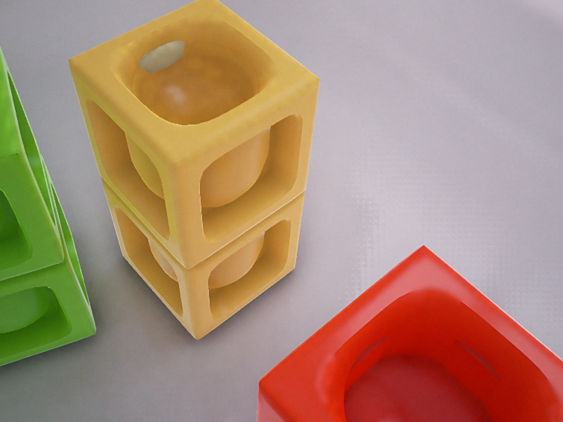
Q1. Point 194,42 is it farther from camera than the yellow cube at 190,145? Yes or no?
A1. yes

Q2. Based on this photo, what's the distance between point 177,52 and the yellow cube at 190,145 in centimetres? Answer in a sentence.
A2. The distance from point 177,52 to the yellow cube at 190,145 is 3.9 centimeters.

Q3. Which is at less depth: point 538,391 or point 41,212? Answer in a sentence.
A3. Of point 41,212 and point 538,391, the one nearer the lens is point 538,391.

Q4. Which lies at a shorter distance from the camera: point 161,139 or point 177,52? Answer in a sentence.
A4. Of point 161,139 and point 177,52, the shallower in depth is point 161,139.

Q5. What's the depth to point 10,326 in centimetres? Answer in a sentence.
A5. Point 10,326 is at a depth of 18.6 centimeters.

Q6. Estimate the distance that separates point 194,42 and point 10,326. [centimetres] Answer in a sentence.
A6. distance from point 194,42 to point 10,326 is roughly 9.9 centimeters

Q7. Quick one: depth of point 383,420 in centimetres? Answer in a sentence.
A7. The distance between the camera and point 383,420 comes out to 12.4 centimeters.

